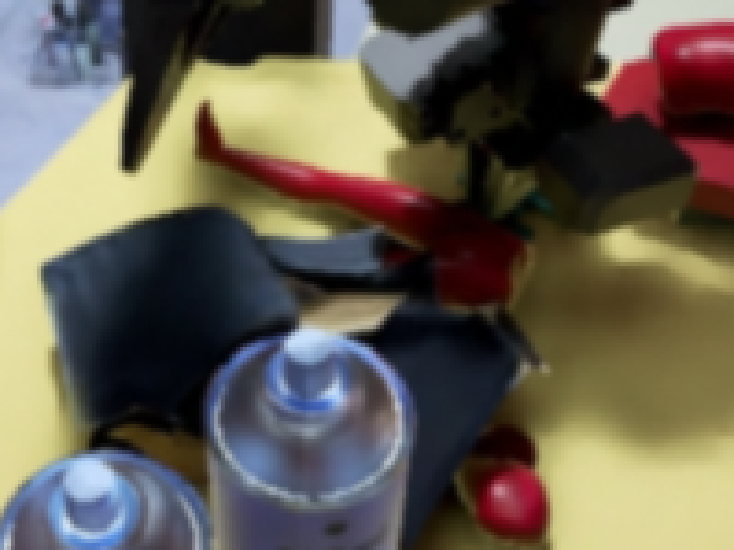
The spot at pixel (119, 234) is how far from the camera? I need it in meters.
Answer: 0.621
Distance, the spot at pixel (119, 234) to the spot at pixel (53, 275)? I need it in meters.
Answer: 0.039
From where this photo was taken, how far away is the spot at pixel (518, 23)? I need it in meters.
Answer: 0.581
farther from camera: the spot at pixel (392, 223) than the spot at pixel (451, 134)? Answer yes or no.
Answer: yes
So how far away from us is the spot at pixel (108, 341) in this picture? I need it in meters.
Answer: 0.586
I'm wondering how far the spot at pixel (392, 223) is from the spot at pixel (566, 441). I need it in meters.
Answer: 0.136
